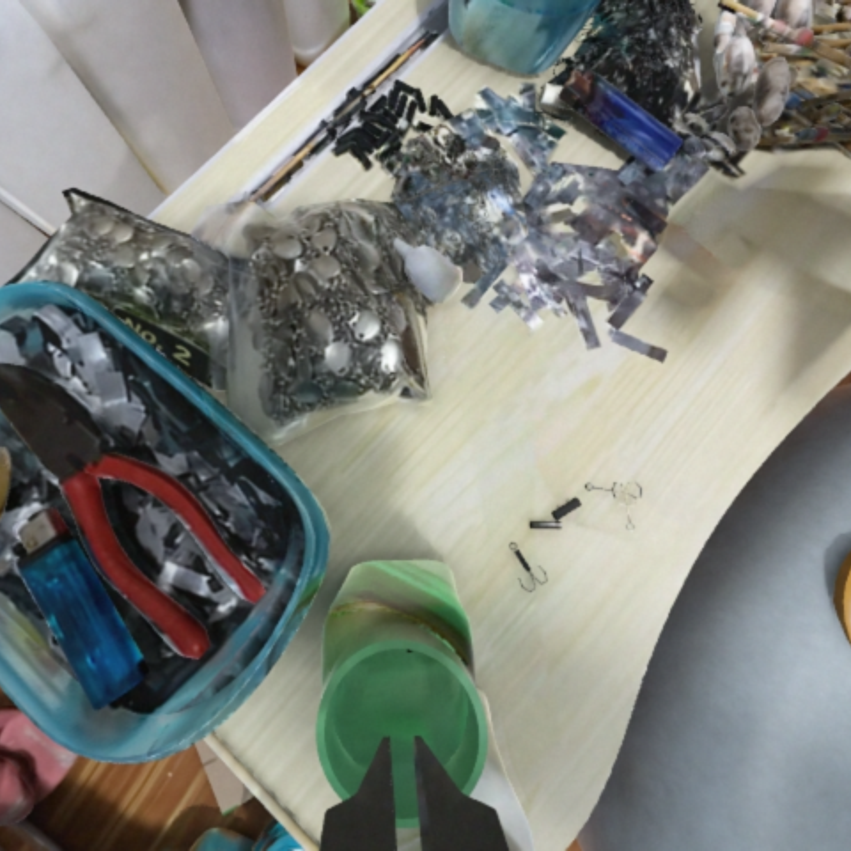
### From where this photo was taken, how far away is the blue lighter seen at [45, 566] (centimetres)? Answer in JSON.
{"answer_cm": 16.7}

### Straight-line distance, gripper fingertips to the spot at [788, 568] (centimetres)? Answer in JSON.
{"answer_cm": 28.0}

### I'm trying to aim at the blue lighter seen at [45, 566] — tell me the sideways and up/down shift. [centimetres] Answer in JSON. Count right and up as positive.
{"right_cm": -14.7, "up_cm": 3.3}

